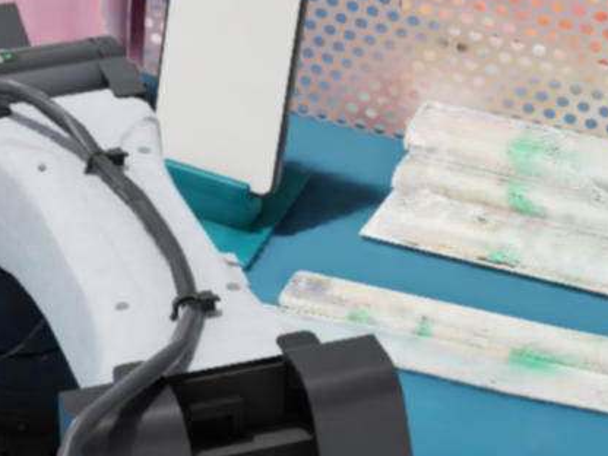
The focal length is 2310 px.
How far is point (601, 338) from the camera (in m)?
1.135
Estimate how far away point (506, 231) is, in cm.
118.9
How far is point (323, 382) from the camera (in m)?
0.621
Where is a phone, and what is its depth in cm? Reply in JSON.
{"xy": [215, 5], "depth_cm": 115.4}
